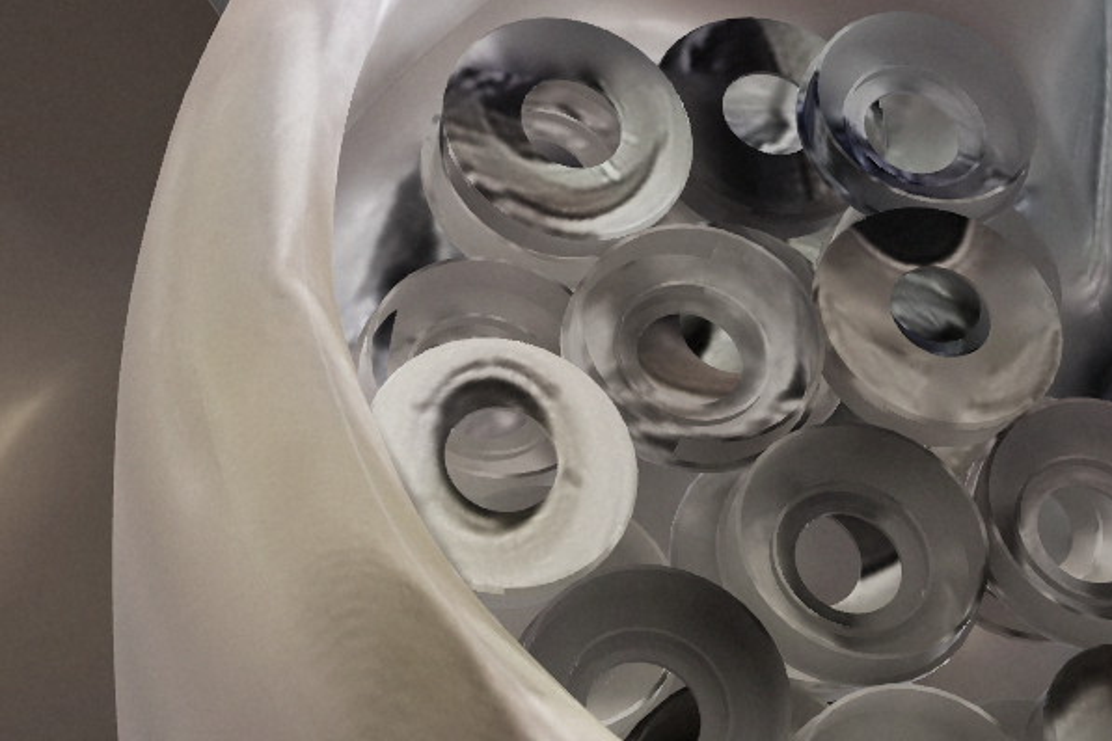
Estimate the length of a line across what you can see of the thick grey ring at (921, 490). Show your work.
Actual span: about 13.2 cm
Opposite edges: (769, 445), (947, 662)
Apparent span = sqrt((947 - 769)^2 + (662 - 445)^2) = 281 px
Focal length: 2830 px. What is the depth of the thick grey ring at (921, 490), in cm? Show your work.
Distance = focal length * actual span / apparent span = 2830 * 13.2 / 281 = 132.9 cm
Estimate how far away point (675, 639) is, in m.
1.301
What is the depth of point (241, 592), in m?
1.121
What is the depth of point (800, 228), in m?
1.498
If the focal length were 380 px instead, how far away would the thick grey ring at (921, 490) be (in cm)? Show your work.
Distance = focal length * actual span / apparent span = 380 * 13.2 / 281 = 17.9 cm
